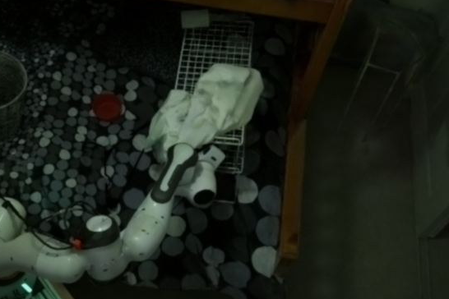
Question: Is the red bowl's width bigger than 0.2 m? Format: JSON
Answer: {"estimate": false}

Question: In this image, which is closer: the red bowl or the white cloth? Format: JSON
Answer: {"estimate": "white cloth"}

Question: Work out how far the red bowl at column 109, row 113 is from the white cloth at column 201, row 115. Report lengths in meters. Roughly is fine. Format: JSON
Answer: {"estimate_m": 0.6}

